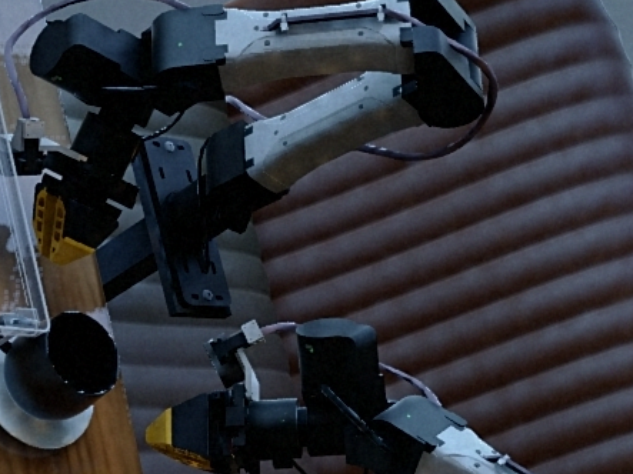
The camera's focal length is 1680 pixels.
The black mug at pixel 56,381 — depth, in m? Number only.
1.52
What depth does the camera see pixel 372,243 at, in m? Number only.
2.41
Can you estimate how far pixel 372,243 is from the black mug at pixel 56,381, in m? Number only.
0.95
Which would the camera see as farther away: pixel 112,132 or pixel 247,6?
pixel 247,6
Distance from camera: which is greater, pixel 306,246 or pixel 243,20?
pixel 306,246
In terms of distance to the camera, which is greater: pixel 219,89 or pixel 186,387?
pixel 186,387
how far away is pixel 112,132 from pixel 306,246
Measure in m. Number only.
0.88
